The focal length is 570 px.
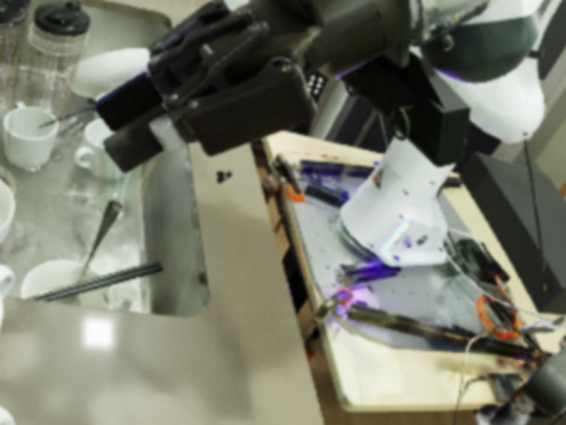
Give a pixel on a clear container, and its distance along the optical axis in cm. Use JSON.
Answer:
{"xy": [43, 81], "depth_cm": 88.5}

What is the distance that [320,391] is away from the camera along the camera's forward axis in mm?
1694

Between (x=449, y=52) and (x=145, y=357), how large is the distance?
1.159ft

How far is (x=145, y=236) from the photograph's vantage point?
836mm

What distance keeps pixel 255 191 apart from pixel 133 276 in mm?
185

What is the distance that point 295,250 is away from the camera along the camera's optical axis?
1.04 metres

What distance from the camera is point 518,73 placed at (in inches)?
29.95

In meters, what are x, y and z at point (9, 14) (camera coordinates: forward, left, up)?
(0.790, 0.423, 0.321)

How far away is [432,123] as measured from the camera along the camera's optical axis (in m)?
0.32

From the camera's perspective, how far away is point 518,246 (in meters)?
1.23

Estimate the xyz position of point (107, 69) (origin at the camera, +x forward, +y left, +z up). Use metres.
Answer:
(0.943, 0.303, 0.254)

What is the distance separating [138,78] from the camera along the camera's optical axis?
0.32 m

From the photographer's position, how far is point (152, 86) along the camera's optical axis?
0.32 meters
